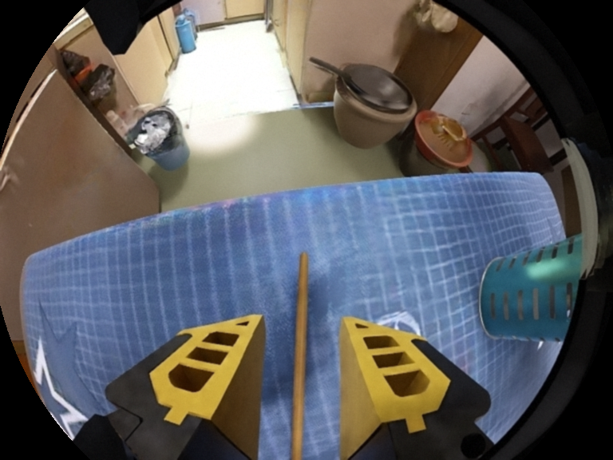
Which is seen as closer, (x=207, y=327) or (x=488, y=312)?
(x=207, y=327)

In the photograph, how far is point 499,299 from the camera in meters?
0.112

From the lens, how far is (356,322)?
79 mm

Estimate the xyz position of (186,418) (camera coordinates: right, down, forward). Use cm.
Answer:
(-2.2, 3.5, 2.5)

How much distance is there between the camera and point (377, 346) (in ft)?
0.224

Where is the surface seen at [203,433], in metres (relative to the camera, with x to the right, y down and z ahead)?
(-0.019, 0.037, 0.024)

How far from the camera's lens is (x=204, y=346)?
0.054 metres

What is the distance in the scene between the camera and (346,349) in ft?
0.236

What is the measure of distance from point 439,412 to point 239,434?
49 millimetres

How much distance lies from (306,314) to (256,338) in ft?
0.165

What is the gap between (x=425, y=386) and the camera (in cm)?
3.8

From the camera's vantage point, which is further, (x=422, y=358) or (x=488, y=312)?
(x=488, y=312)

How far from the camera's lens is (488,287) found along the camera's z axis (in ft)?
0.415

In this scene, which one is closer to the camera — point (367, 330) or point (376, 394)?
point (376, 394)

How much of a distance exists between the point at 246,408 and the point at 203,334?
2.8 cm

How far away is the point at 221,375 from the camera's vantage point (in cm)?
4.1

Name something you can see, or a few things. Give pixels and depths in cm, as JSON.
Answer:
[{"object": "plain brown chopstick", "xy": [304, 285], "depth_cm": 12.2}]

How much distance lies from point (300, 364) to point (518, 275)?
0.162m
